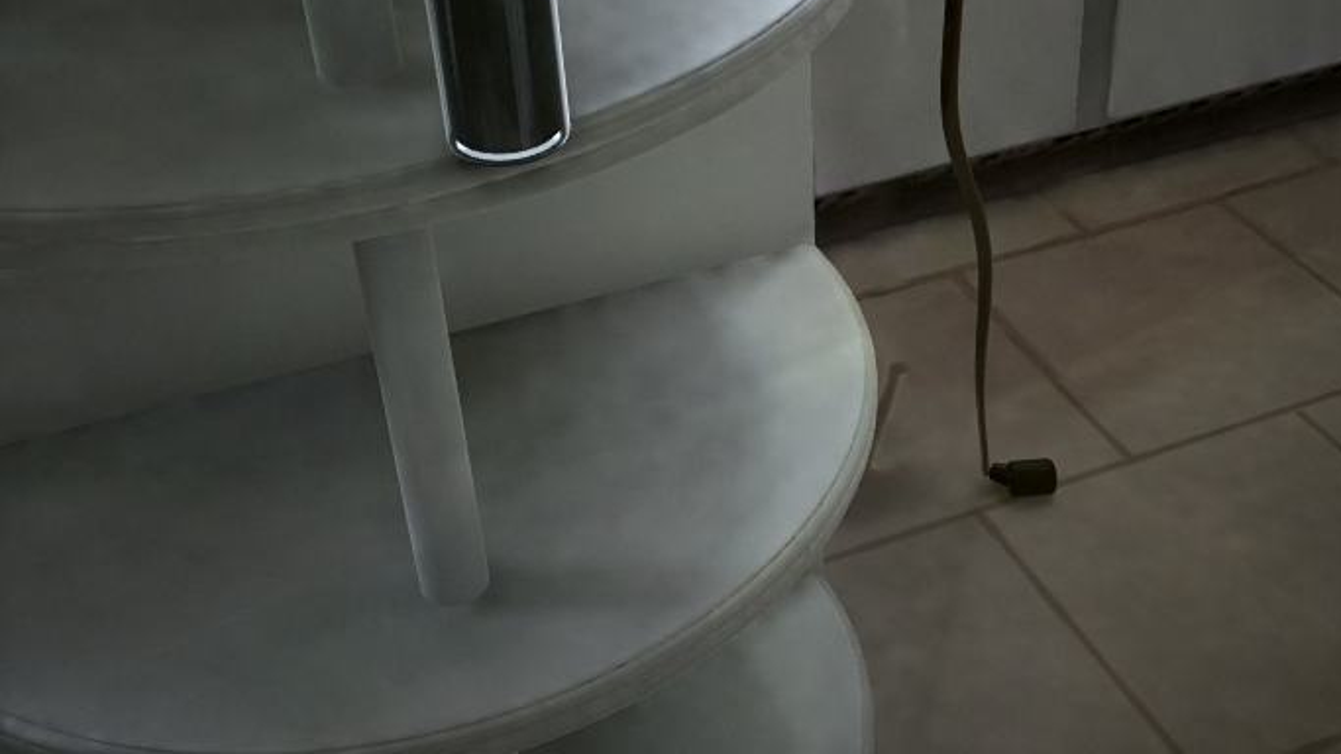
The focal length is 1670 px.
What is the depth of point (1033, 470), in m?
1.315
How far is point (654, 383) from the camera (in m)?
0.905
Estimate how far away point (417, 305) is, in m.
0.679
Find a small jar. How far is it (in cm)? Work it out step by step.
Position in the image: (517, 93)
Edges: (434, 61), (561, 47)
Span in the image = sqrt((561 - 434)**2 + (61 - 47)**2) = 128 px
Actual span ~ 4.2 cm
Distance = focal length * actual span / span in the image = 1670 * 4.2 / 128 = 54.8 cm
